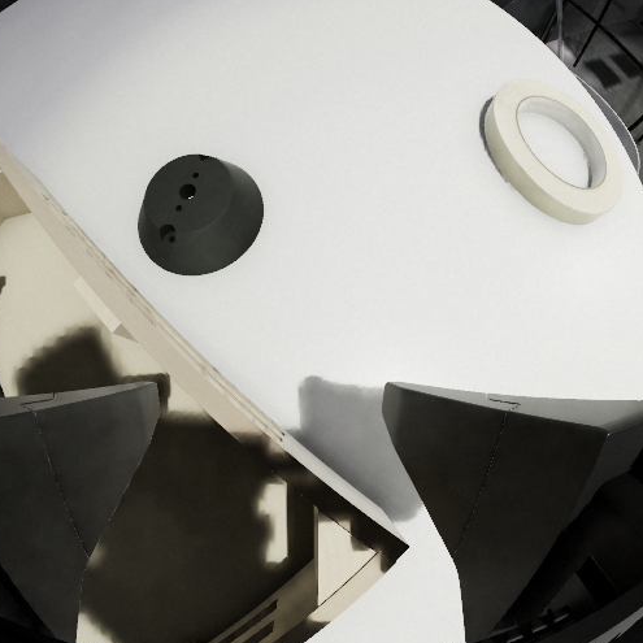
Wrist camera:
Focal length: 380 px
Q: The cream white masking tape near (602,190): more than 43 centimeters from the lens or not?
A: no
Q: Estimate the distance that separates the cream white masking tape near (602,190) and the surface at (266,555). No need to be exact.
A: 29 centimeters
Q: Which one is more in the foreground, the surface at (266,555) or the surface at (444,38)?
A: the surface at (266,555)
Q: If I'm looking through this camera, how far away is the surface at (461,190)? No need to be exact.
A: 21 centimeters
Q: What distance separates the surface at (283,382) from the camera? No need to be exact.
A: 18 centimeters
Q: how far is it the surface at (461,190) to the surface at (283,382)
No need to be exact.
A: 15 centimeters
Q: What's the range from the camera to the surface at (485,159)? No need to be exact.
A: 21 centimeters
